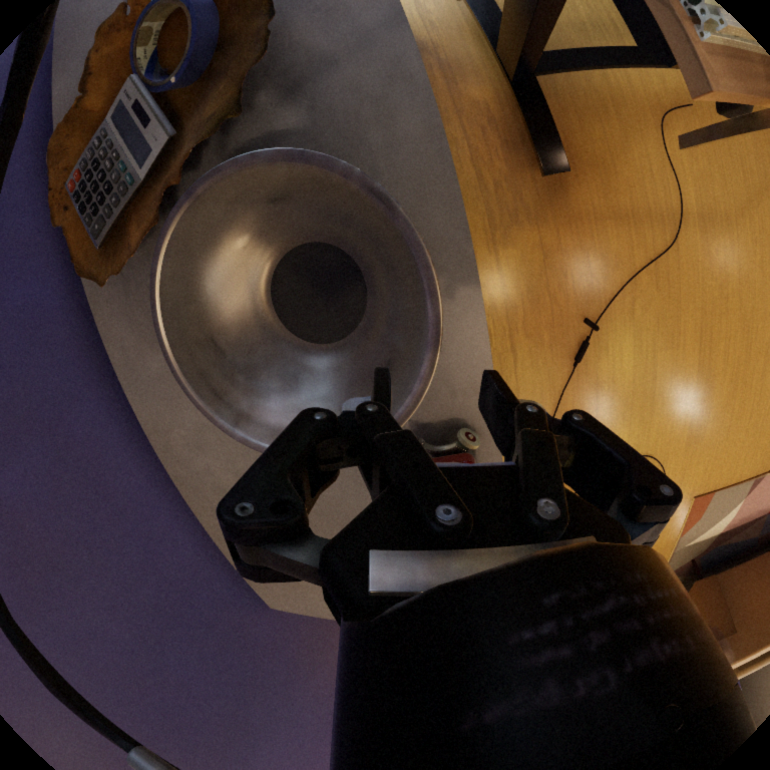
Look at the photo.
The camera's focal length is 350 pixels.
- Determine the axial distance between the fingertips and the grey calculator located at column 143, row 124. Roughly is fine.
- 4 in
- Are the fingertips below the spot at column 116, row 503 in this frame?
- no
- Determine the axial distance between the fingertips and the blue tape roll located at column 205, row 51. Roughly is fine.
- 4 in
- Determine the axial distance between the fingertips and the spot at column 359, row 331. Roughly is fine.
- 4 in
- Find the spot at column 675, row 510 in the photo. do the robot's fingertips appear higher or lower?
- higher
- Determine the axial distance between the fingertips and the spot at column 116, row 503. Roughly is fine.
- 3 in
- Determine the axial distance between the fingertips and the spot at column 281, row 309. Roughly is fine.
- 4 in
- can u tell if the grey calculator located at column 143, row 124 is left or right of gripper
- left
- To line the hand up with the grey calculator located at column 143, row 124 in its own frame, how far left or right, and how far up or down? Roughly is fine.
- left 9 in, up 7 in
